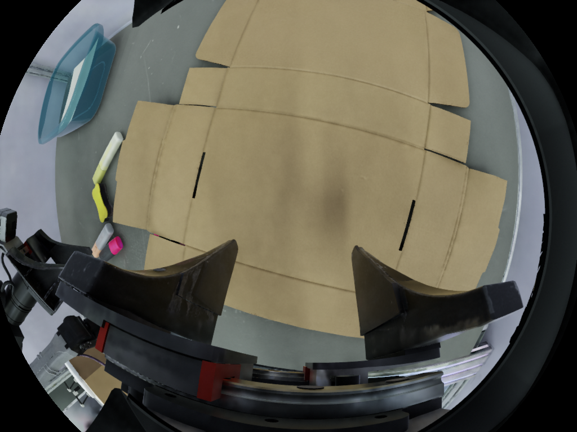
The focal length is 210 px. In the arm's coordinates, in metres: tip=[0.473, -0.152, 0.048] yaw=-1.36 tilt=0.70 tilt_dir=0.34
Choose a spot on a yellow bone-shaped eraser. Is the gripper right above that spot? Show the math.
Yellow bone-shaped eraser: pixel (102, 206)
Where the gripper would land: (304, 221)
Gap right in the image ≈ -0.365 m
Gap up in the image ≈ 0.001 m
Image right, in the arm's axes = (cos(yaw), sin(yaw)) = (cos(-1.36), sin(-1.36)) = (0.209, -0.978)
Image up, in the arm's axes = (-sin(yaw), cos(yaw)) = (0.978, 0.209)
Move = gap right * image right + gap up * image up = -0.365 * (0.209, -0.978) + 0.001 * (0.978, 0.209) = (-0.075, 0.357) m
Target = tip + move = (0.473, -0.152) + (-0.075, 0.357) = (0.398, 0.205) m
Length of the move = sqrt((-0.075)^2 + 0.357^2) = 0.365 m
Lined up (within 0.02 m)? 0.365 >= 0.02, so no
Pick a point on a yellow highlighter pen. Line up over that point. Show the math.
Yellow highlighter pen: pixel (114, 148)
Where the gripper would land: (304, 221)
Gap right in the image ≈ -0.327 m
Gap up in the image ≈ 0.105 m
Image right, in the arm's axes = (cos(yaw), sin(yaw)) = (cos(-1.36), sin(-1.36)) = (0.209, -0.978)
Image up, in the arm's axes = (-sin(yaw), cos(yaw)) = (0.978, 0.209)
Move = gap right * image right + gap up * image up = -0.327 * (0.209, -0.978) + 0.105 * (0.978, 0.209) = (0.034, 0.342) m
Target = tip + move = (0.473, -0.152) + (0.034, 0.342) = (0.507, 0.190) m
Length of the move = sqrt(0.034^2 + 0.342^2) = 0.344 m
Lined up already (within 0.02 m)? 0.344 >= 0.02, so no
